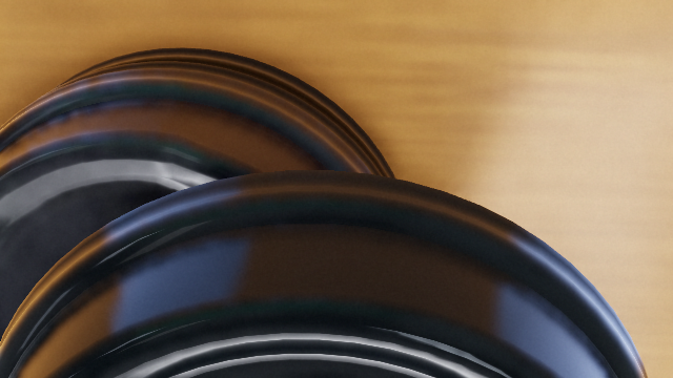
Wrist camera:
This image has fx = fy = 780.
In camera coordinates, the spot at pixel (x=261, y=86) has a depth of 12.4 centimetres.
